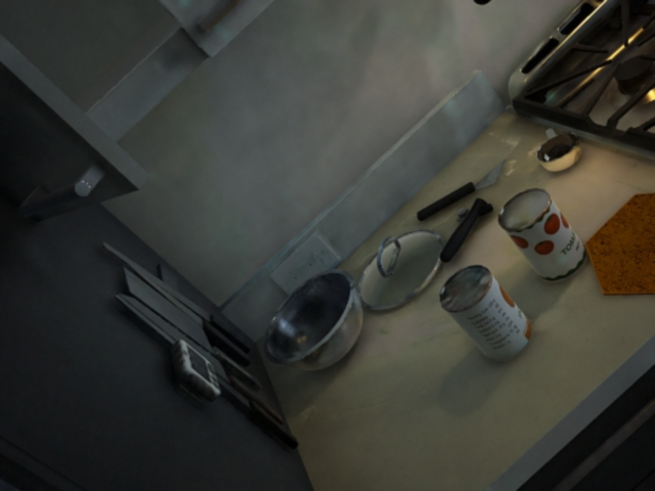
The z-distance from the camera to the kitchen timer near [186, 362] is 81.9 centimeters.
The z-distance from the camera to the point at [236, 386] is 96.4 centimeters.
The z-distance from the camera to the steel mixing bowl near [301, 322] is 122.3 centimeters.
The z-distance from the camera to the small round cup near [561, 152] is 111.8 centimeters.
The z-distance from the camera to the lid near [384, 289] is 114.4 centimeters.
The z-distance from the camera to the point at [546, 242] is 88.3 centimeters.
